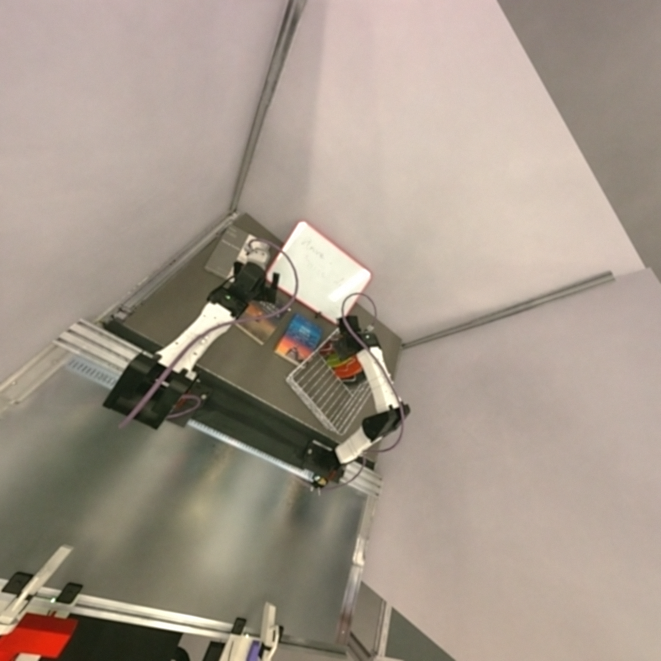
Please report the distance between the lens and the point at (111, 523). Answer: About 22.8 inches
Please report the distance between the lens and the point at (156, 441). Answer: About 26.4 inches
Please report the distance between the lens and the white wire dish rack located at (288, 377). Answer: About 34.1 inches
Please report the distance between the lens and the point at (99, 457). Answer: About 23.7 inches
